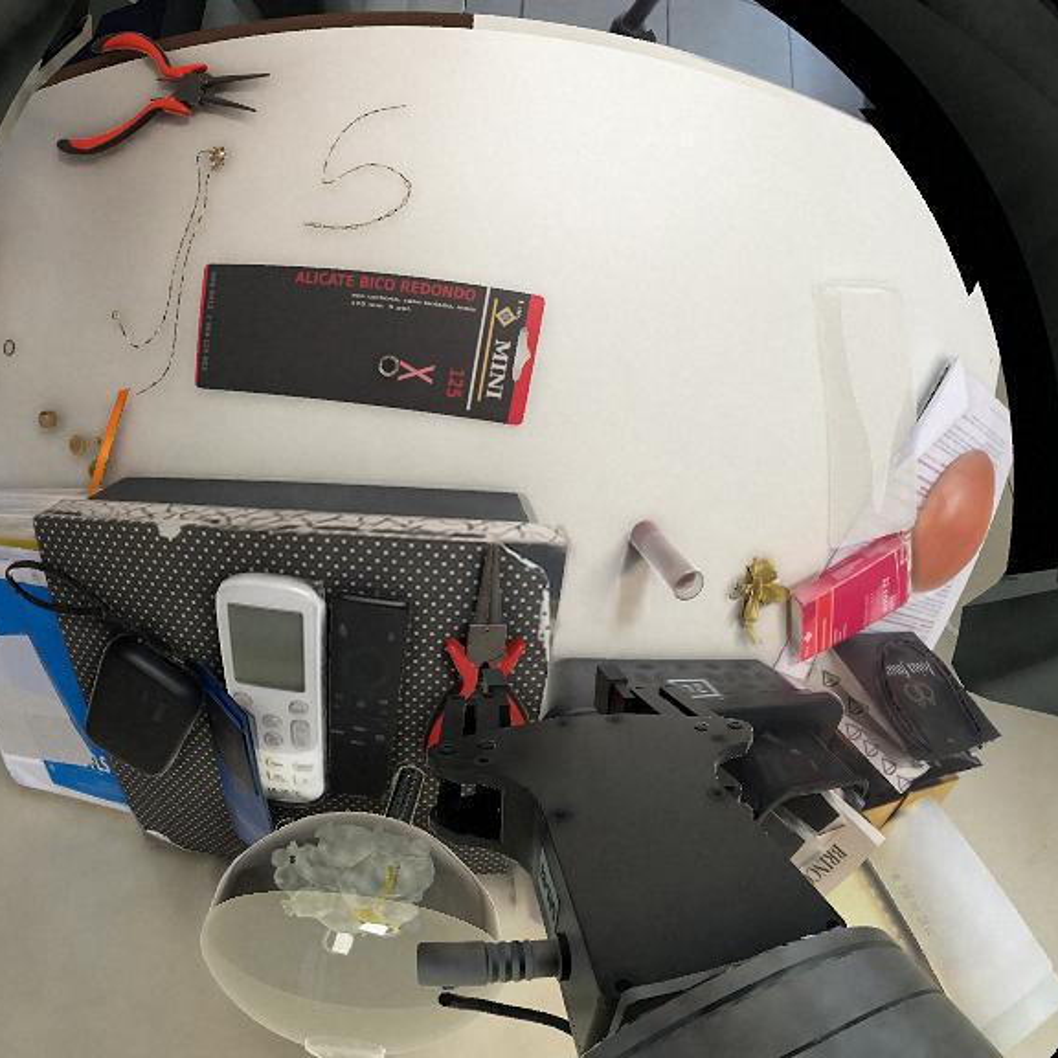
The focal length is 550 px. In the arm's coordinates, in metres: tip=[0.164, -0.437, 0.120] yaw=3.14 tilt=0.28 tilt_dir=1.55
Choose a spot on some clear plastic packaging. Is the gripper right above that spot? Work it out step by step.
Clear plastic packaging: pixel (880, 381)
Going straight down, the gripper lands at: (530, 622)
Error right in the picture ~ 0.255 m
Error up in the picture ~ 0.121 m
Picture right, in the arm's axes = (cos(yaw), sin(yaw)) = (cos(3.14), sin(3.14)) = (-1.000, 0.002)
Picture up, in the arm's axes = (-sin(yaw), cos(yaw)) = (-0.002, -1.000)
Move = error right * picture right + error up * picture up = 0.255 * (-1.000, 0.002) + 0.121 * (-0.002, -1.000) = (-0.255, -0.120) m
New position = tip + move = (0.164, -0.437) + (-0.255, -0.120) = (-0.091, -0.557) m
Distance to move = sqrt((-0.255)**2 + (-0.120)**2) = 0.282 m
Lined up (within 0.02 m)? 0.282 >= 0.02, so no
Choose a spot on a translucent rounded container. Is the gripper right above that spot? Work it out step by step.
Translucent rounded container: pixel (337, 838)
Going straight down, the gripper lands at: (530, 622)
Error right in the picture ~ -0.087 m
Error up in the picture ~ -0.073 m
Picture right, in the arm's axes = (cos(yaw), sin(yaw)) = (cos(3.14), sin(3.14)) = (-1.000, 0.002)
Picture up, in the arm's axes = (-sin(yaw), cos(yaw)) = (-0.002, -1.000)
Move = error right * picture right + error up * picture up = -0.087 * (-1.000, 0.002) + (-0.073) * (-0.002, -1.000) = (0.087, 0.073) m
New position = tip + move = (0.164, -0.437) + (0.087, 0.073) = (0.251, -0.364) m
Distance to move = sqrt(0.087**2 + 0.073**2) = 0.114 m
Lined up (within 0.02 m)? 0.114 >= 0.02, so no
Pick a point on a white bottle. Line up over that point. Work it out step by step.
White bottle: pixel (919, 838)
Going straight down, the gripper lands at: (530, 622)
Error right in the picture ~ 0.308 m
Error up in the picture ~ -0.176 m
Picture right, in the arm's axes = (cos(yaw), sin(yaw)) = (cos(3.14), sin(3.14)) = (-1.000, 0.002)
Picture up, in the arm's axes = (-sin(yaw), cos(yaw)) = (-0.002, -1.000)
Move = error right * picture right + error up * picture up = 0.308 * (-1.000, 0.002) + (-0.176) * (-0.002, -1.000) = (-0.308, 0.177) m
New position = tip + move = (0.164, -0.437) + (-0.308, 0.177) = (-0.144, -0.260) m
Distance to move = sqrt((-0.308)**2 + 0.177**2) = 0.355 m
Lined up before the move (within 0.02 m)? 0.355 >= 0.02, so no
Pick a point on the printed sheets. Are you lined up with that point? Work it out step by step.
Printed sheets: pixel (934, 438)
Going straight down, the gripper lands at: (530, 622)
Error right in the picture ~ 0.339 m
Error up in the picture ~ 0.087 m
Picture right, in the arm's axes = (cos(yaw), sin(yaw)) = (cos(3.14), sin(3.14)) = (-1.000, 0.002)
Picture up, in the arm's axes = (-sin(yaw), cos(yaw)) = (-0.002, -1.000)
Move = error right * picture right + error up * picture up = 0.339 * (-1.000, 0.002) + 0.087 * (-0.002, -1.000) = (-0.339, -0.086) m
New position = tip + move = (0.164, -0.437) + (-0.339, -0.086) = (-0.175, -0.523) m
Distance to move = sqrt((-0.339)**2 + (-0.086)**2) = 0.350 m
Lined up (within 0.02 m)? 0.350 >= 0.02, so no
